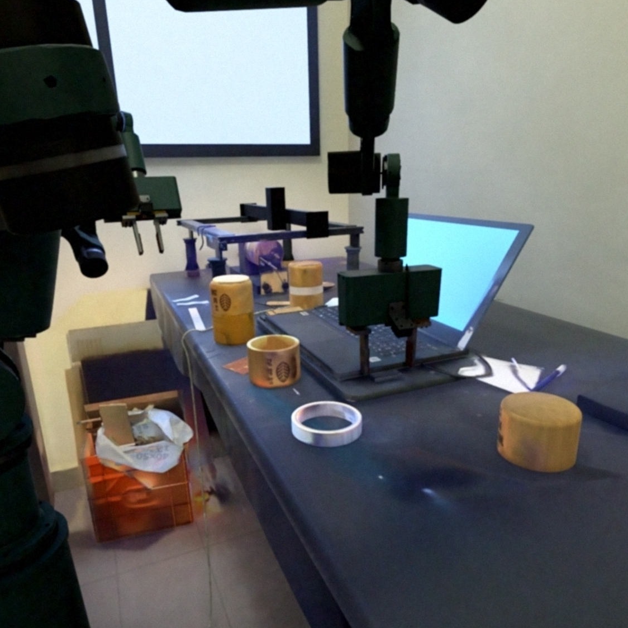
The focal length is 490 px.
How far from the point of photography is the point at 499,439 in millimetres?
591

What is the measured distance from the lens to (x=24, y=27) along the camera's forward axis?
229 mm

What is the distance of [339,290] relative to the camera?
2.343ft

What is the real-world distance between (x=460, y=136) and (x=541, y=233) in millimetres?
401

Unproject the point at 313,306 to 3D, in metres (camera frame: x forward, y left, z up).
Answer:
(1.213, 0.000, 0.018)

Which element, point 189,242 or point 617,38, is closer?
point 617,38

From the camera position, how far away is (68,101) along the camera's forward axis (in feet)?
0.795

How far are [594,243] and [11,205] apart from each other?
1116 mm

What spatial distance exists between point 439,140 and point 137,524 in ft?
5.103

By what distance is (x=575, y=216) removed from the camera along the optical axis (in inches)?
43.44

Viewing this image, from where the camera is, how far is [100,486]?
5.043 ft

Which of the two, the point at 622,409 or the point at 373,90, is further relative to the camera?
the point at 622,409

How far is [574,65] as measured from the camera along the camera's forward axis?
106.6 cm

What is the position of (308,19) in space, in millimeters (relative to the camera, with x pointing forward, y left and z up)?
(1828, 21, 1070)

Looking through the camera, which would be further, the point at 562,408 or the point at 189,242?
the point at 189,242

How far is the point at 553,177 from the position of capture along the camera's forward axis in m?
1.143

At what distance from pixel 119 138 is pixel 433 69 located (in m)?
1.434
